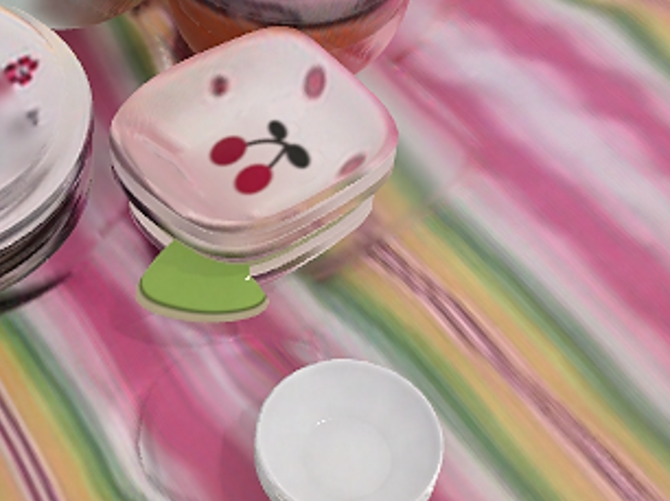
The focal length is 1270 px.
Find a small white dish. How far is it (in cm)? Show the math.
Position in the image: (327, 456)
Opposite edges: (256, 441), (442, 441)
Size in pixels = 442 - 256 = 186 px
Physical size ≈ 7.8 cm
Distance from the camera = focal length · physical size / size in pixels = 1270 · 7.8 / 186 = 53.3 cm
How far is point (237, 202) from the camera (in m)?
0.587
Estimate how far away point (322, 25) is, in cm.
62.5
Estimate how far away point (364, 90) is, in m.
0.590
